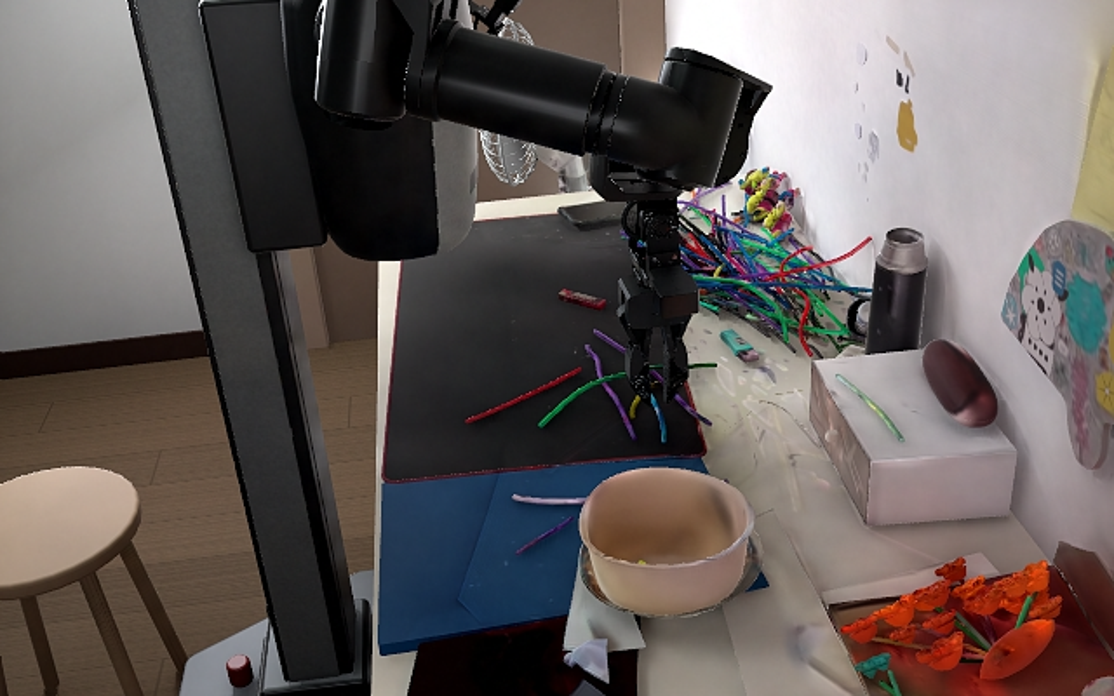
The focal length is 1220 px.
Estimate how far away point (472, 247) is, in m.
2.062
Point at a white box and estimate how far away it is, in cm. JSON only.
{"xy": [925, 477], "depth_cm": 131.7}
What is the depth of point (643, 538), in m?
1.291
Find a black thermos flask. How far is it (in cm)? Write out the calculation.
Position in the image: (892, 317)
Edges: (872, 289), (923, 295)
Apparent size = √((923 − 872)² + (295 − 289)²) = 51 px
Actual size ≈ 6.2 cm
Depth = focal length × actual size ÷ apparent size = 1220 × 6.2 ÷ 51 = 148.3 cm
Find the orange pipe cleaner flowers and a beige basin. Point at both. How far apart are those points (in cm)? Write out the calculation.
Orange pipe cleaner flowers: pixel (1003, 663), depth ≈ 109.9 cm
Beige basin: pixel (691, 547), depth ≈ 128.9 cm
Difference in the image plane ≈ 27.0 cm
Depth difference = 128.9 − 109.9 = 19.0 cm
Straight-line distance = √(difference in the image plane² + depth difference²) = √(27.0² + 19.0²) = 33.0 cm
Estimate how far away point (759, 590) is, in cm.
125.3
